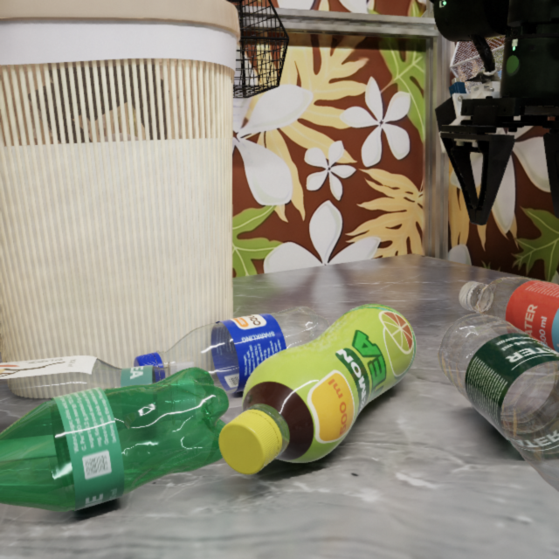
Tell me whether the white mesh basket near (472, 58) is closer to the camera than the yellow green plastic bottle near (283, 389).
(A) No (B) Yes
(A)
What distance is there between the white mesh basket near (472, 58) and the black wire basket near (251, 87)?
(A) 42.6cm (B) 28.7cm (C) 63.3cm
(B)
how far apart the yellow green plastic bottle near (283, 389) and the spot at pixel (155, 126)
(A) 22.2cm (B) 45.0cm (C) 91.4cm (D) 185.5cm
(A)
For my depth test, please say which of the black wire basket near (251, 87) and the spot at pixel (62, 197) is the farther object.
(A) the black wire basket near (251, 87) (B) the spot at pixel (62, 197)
(A)
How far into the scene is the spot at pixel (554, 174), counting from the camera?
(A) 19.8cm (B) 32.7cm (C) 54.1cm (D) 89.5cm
(C)
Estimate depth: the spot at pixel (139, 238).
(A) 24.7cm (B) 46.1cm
(B)
